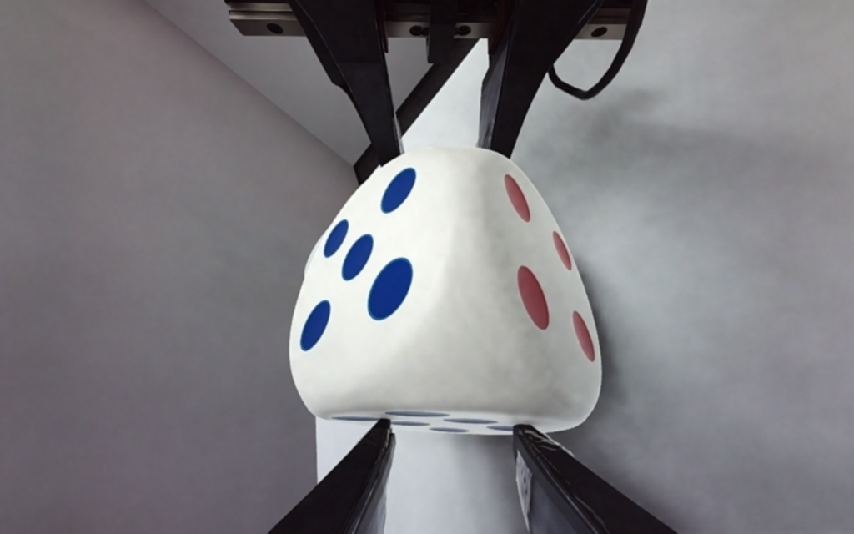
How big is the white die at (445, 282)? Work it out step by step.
Actual size: about 8.6 cm
Opposite edges: (445, 145), (445, 433)
Size in pixels = 433 - 145 = 288 px
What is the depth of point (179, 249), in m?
0.676
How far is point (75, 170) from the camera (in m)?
0.631
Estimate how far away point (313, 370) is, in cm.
7.2
